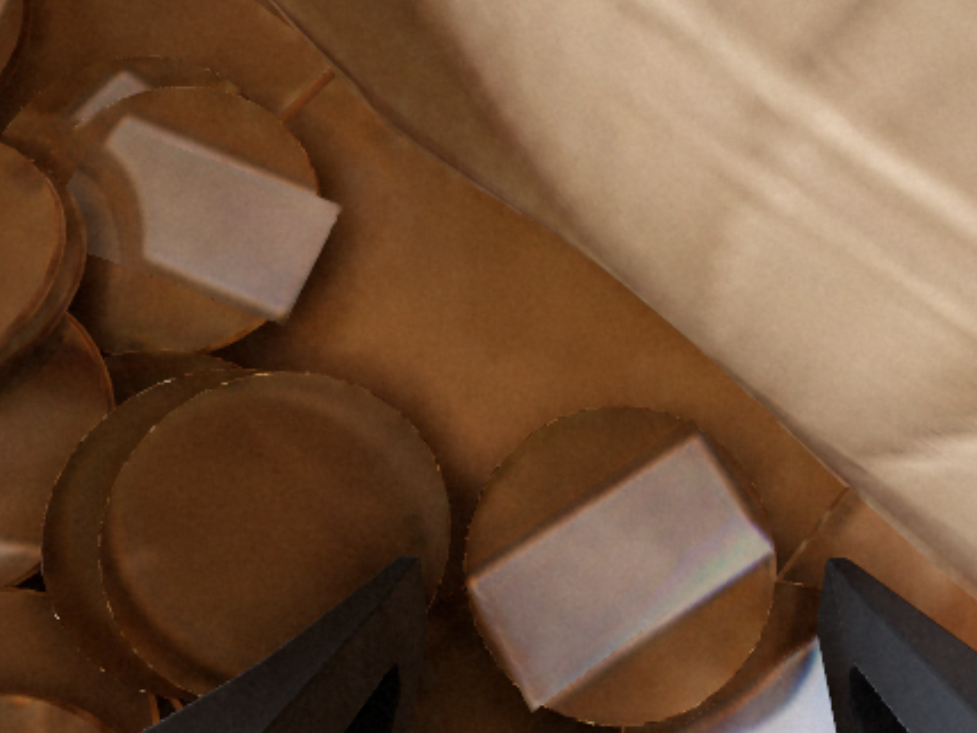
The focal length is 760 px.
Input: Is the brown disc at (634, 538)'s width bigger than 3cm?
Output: yep
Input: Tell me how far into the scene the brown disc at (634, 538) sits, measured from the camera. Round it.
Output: about 12cm
